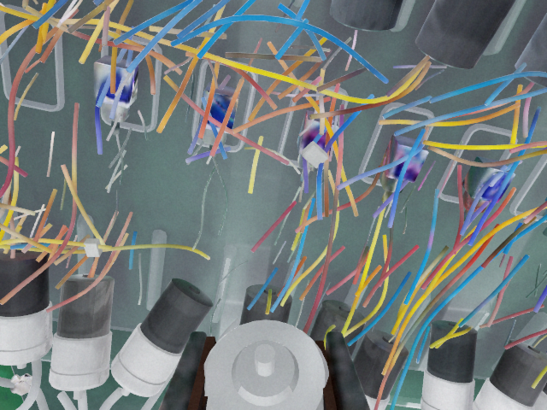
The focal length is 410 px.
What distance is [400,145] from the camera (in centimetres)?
16.5

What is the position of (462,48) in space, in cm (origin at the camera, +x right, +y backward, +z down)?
(6.6, -14.5, -5.5)

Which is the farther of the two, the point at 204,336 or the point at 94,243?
the point at 94,243

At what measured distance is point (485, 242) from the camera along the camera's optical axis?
0.579 feet

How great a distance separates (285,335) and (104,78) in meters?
0.115

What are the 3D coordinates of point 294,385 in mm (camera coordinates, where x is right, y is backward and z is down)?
(4, -83, 36)

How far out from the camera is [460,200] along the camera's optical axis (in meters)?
0.180

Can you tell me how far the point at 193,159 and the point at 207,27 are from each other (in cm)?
4.6

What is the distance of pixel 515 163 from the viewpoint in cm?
16.7

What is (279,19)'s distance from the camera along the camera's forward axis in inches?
4.86

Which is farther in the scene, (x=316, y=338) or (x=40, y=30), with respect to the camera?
(x=316, y=338)

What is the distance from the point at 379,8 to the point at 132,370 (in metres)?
0.181

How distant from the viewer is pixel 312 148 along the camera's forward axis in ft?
0.444

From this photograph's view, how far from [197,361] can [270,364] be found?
0.019 meters

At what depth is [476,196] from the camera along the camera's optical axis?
0.558 ft

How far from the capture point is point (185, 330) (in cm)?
19.5

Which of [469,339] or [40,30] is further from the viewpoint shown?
[469,339]
